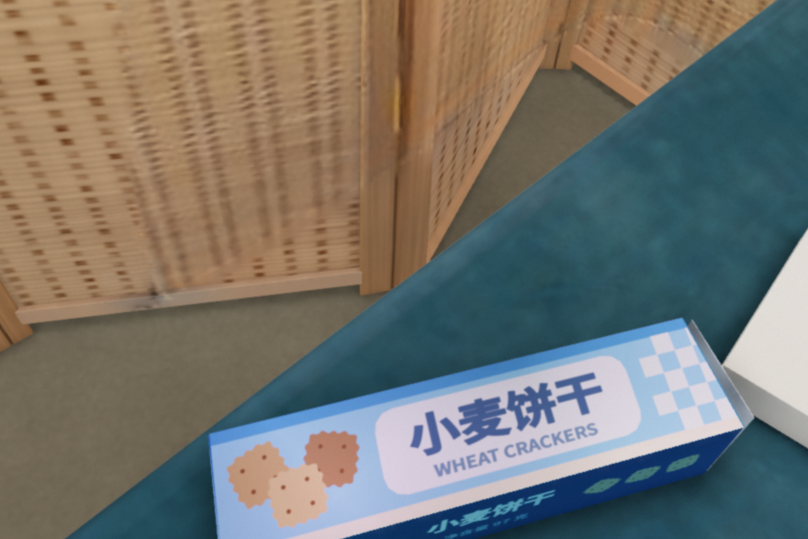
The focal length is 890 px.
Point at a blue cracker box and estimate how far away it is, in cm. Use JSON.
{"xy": [645, 396], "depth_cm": 36.0}
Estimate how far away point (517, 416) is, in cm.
35.2
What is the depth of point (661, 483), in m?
0.391
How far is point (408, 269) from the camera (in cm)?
127.9
